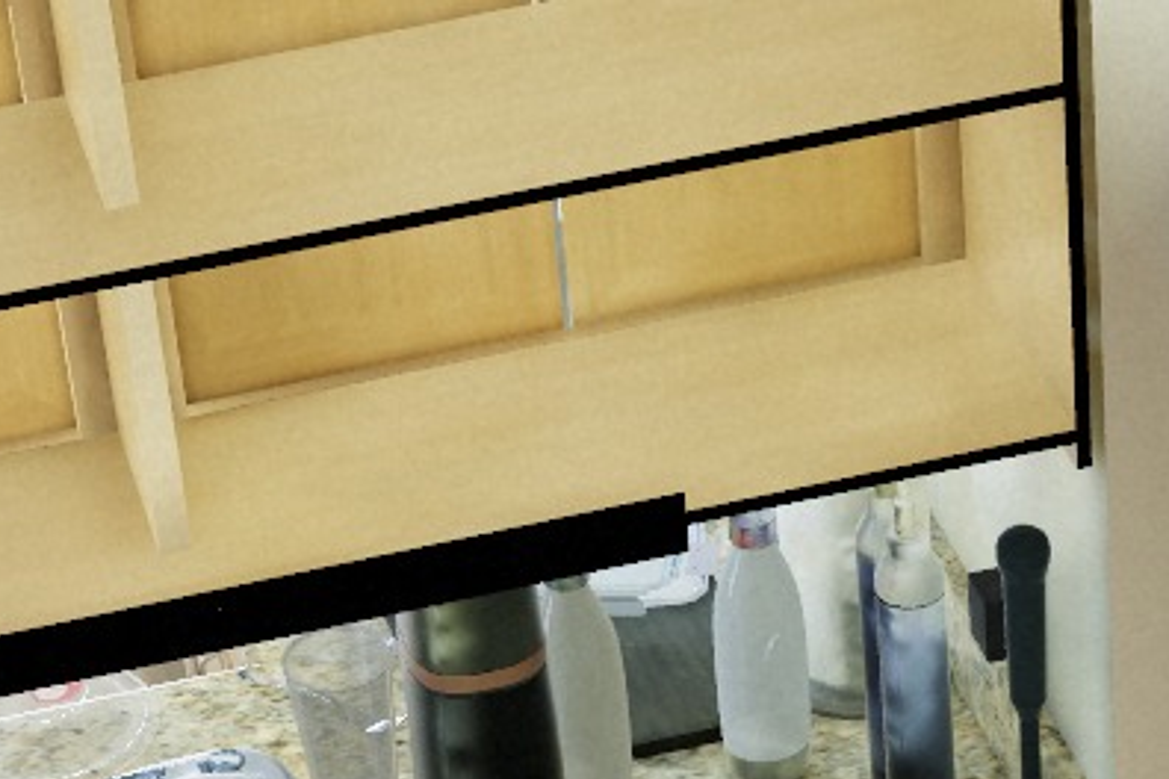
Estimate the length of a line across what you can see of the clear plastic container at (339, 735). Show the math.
Physical span ≈ 8.4 cm
Endpoints: (301, 738), (395, 732)
Span in pixels = √((395 − 301)² + (738 − 732)²) = 94 px
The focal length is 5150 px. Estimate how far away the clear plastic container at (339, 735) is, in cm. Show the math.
Distance from the camera = focal length × physical span ÷ span in pixels = 5150 × 8.4 ÷ 94 = 460.2 cm
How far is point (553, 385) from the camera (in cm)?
433.7
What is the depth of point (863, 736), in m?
4.751
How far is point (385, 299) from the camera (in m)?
4.356
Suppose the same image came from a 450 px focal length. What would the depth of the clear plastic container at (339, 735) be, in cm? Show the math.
Distance from the camera = focal length × physical span ÷ span in pixels = 450 × 8.4 ÷ 94 = 40.2 cm
